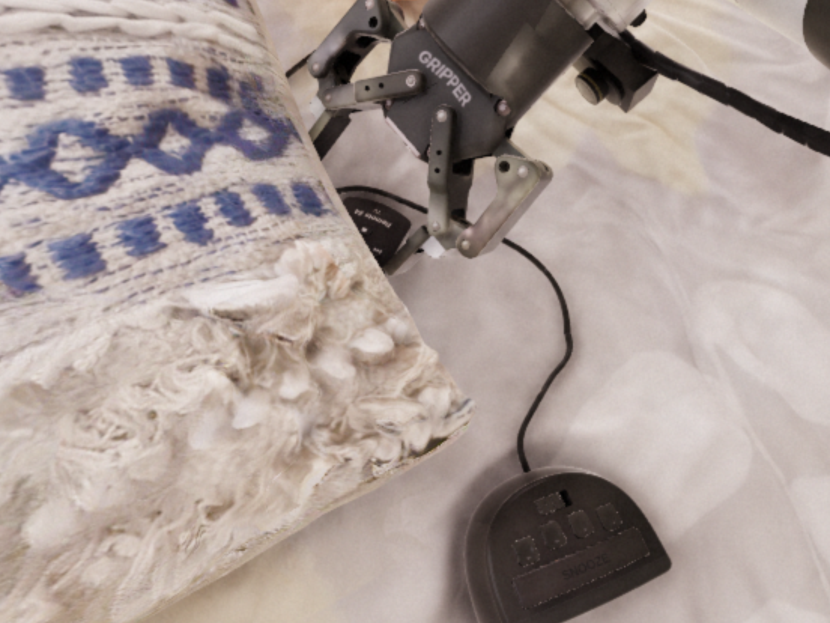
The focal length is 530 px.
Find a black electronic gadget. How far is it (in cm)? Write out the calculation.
Pixel: (584, 537)
Edge pixels: (467, 586), (635, 502)
Apparent span = √((635 - 467)² + (586 - 502)²) = 188 px
Physical span ≈ 9.4 cm
Depth = focal length × physical span / apparent span = 530 × 9.4 / 188 = 26.5 cm
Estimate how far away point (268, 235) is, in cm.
24.5
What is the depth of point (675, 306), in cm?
35.4
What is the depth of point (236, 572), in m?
0.255
